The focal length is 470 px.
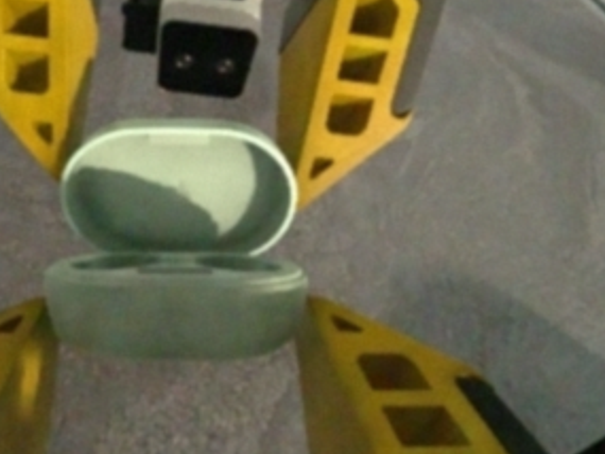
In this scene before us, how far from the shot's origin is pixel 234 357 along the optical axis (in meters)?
0.093

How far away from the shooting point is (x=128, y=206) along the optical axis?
0.399ft

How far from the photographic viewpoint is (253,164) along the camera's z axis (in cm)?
12.2

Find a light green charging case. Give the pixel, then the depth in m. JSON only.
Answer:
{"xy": [141, 191], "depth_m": 0.120}

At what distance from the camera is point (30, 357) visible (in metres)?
0.083

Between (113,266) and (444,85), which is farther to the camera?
(444,85)

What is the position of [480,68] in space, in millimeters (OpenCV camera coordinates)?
(117, -115, 382)

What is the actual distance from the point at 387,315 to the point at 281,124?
108 mm

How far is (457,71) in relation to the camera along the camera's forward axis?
374 mm

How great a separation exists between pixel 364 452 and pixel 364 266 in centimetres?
15.4

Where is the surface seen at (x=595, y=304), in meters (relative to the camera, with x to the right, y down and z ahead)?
(0.120, 0.034, 0.249)

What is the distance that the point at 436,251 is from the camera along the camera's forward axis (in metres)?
0.249

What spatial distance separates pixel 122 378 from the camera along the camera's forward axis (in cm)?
16.7

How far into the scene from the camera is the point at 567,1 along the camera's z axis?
49.5cm

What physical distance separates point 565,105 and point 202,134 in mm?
325

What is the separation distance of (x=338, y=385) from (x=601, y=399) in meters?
0.166
